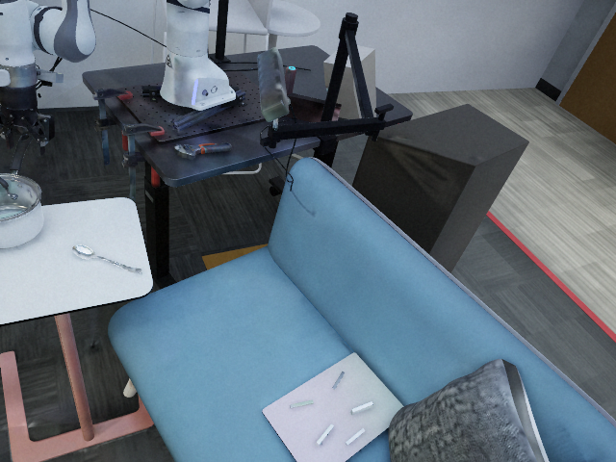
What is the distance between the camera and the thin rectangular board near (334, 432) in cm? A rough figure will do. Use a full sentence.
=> The distance from the camera to the thin rectangular board near (334, 432) is 110 cm.
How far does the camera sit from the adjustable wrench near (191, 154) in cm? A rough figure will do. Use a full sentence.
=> The z-distance from the camera to the adjustable wrench near (191, 154) is 126 cm.
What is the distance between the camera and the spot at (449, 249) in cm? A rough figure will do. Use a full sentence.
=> The range from the camera to the spot at (449, 249) is 199 cm.
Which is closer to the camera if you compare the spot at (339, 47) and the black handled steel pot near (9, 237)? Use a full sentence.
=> Comparing how far the spot at (339, 47) and the black handled steel pot near (9, 237) are from the camera, the nearer is the black handled steel pot near (9, 237).
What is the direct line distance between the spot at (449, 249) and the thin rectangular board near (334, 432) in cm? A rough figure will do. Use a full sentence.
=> The direct distance between the spot at (449, 249) and the thin rectangular board near (334, 432) works out to 111 cm.
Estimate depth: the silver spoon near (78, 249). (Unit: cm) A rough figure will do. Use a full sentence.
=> The range from the camera to the silver spoon near (78, 249) is 113 cm.
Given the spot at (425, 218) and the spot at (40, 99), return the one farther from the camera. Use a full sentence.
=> For the spot at (425, 218) versus the spot at (40, 99), the deeper object is the spot at (40, 99).
